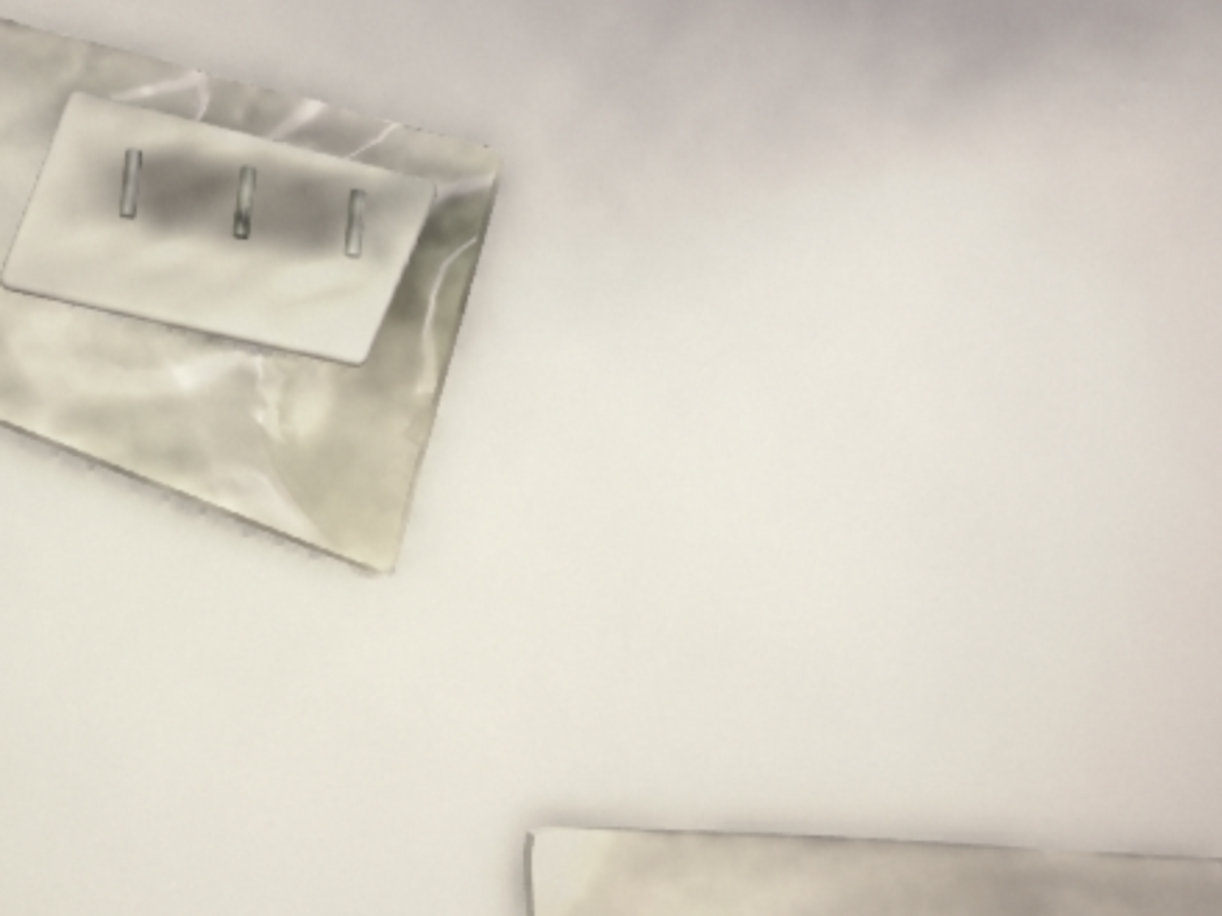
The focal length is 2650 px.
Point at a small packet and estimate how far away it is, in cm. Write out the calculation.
Position in the image: (101, 218)
Edge pixels: (52, 446), (158, 58)
Apparent size = sqrt((158 - 52)^2 + (446 - 58)^2) = 402 px
Physical size: about 7.6 cm
Depth = focal length * physical size / apparent size = 2650 * 7.6 / 402 = 50.1 cm
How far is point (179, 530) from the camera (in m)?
0.471
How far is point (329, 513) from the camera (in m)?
0.469
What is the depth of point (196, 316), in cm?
47.5
